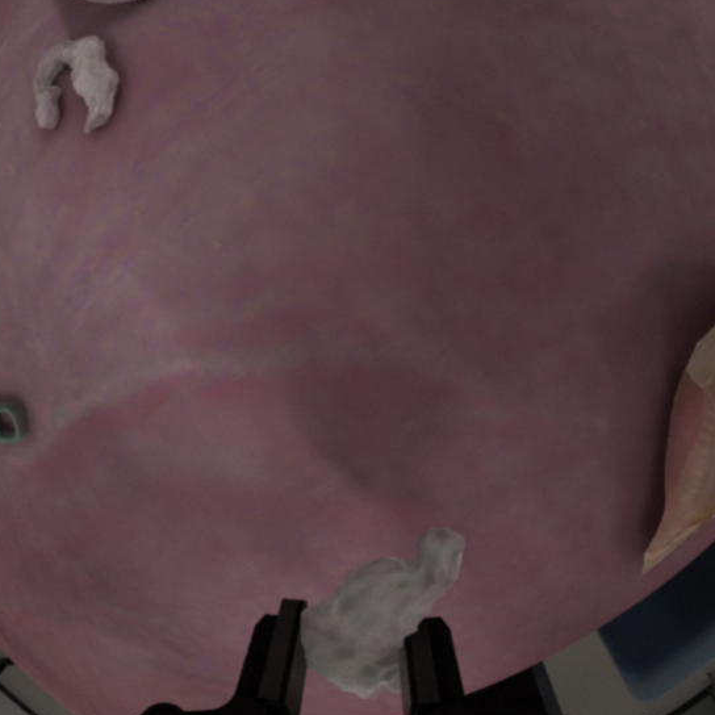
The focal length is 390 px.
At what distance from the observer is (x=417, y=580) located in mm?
87

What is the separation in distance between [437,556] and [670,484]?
12.9 centimetres

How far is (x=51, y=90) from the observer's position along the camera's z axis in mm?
113

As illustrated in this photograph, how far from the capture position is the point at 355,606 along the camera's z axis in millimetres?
83

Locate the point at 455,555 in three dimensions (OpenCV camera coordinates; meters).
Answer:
(0.025, 0.051, 0.089)

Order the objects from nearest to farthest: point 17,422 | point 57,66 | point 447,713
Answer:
point 447,713
point 57,66
point 17,422

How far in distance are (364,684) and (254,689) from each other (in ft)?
0.117

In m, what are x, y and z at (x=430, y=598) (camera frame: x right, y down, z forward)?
(0.018, 0.062, 0.086)

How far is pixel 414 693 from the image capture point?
6.6 cm

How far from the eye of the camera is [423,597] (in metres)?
0.085

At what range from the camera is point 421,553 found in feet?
0.300

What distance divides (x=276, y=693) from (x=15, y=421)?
0.598 feet

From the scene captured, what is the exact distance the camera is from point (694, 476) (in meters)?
0.108

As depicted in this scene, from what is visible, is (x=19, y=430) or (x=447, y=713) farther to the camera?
(x=19, y=430)

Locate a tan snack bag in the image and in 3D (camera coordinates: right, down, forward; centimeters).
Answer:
(714, 461), at (13.5, 3.9, 10.0)

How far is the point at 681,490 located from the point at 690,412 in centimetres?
3.3

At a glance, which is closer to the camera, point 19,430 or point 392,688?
point 392,688

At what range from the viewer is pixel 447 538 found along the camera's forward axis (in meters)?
0.088

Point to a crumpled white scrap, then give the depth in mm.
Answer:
[334, 640], 82 mm
